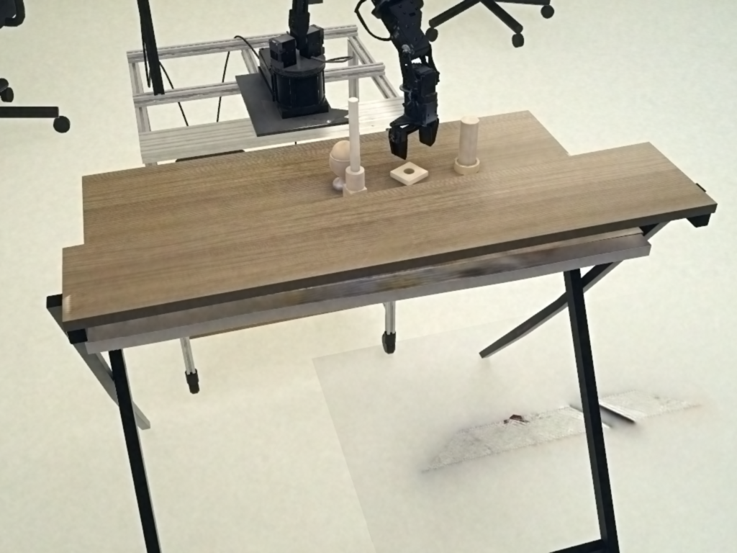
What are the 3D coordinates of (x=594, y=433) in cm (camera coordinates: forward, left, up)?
(149.3, -40.1, -27.7)

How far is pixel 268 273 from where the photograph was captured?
964 millimetres

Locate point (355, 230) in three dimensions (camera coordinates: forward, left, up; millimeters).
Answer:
(1028, 15, 56)

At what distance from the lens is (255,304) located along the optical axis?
111.4cm

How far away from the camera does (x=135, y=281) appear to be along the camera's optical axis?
95.5cm

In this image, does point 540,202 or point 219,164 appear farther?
point 219,164

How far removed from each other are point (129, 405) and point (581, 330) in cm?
77.0

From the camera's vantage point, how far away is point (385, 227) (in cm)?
103.2

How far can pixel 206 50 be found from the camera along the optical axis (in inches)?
71.07

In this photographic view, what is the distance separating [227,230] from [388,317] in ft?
3.301

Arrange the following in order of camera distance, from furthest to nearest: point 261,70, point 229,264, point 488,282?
point 261,70
point 488,282
point 229,264

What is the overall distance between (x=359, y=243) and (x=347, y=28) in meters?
0.990

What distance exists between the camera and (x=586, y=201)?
1073mm

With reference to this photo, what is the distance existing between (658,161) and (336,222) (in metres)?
0.457

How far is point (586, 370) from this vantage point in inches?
58.37

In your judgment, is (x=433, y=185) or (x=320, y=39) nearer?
(x=433, y=185)

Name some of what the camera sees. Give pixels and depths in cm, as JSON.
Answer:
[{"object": "square block", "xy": [401, 173], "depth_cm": 136.9}, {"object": "thin cylinder", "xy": [354, 137], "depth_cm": 124.0}, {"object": "thick cylinder", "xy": [464, 150], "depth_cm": 136.3}]

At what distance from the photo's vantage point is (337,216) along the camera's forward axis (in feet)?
3.455
